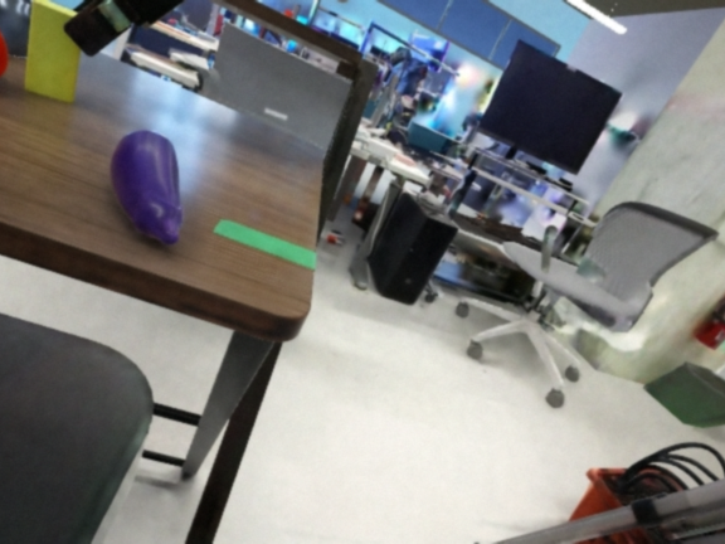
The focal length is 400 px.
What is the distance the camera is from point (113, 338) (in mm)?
1030

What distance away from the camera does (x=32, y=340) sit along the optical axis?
0.279ft

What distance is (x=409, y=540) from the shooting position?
0.911 m

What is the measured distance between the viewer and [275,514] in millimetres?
826

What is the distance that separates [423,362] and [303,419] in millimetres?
657

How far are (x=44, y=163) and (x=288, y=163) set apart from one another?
0.244 m

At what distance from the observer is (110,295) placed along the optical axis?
115.9 centimetres

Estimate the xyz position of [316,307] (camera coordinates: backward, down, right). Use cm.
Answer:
(-160.4, 14.4, -18.6)

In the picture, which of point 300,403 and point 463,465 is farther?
point 463,465

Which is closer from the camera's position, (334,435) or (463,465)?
(334,435)

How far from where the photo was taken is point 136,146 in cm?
19.6

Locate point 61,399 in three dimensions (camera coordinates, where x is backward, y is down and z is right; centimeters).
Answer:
(-7.7, 2.5, -6.0)

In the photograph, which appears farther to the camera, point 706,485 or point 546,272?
point 546,272

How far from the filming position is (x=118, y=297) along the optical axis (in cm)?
116.6

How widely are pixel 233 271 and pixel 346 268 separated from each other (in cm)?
187.0

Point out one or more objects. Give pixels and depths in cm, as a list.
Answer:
- purple eggplant [146, 173]: 18.5 cm
- cable basket [619, 485]: 106.7 cm
- grey office chair [565, 278]: 178.5 cm

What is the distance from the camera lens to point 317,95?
1.233 m

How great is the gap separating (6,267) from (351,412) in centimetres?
104.7
